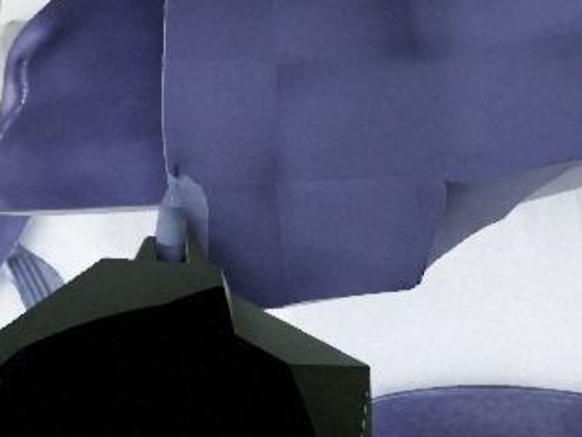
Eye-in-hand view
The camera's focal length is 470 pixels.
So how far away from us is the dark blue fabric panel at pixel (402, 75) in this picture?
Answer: That's 153 millimeters.
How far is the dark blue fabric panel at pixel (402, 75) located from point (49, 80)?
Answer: It comes to 126 millimeters.
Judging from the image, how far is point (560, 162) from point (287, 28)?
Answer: Close to 87 millimeters.
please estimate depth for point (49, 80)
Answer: That's 163 millimeters.
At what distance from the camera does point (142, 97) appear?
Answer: I'd say 163 millimeters.
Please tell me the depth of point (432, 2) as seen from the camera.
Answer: I'd say 159 millimeters.
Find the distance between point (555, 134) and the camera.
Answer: Point (555, 134) sits about 155 millimeters away.
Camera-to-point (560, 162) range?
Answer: 156 millimeters or so.
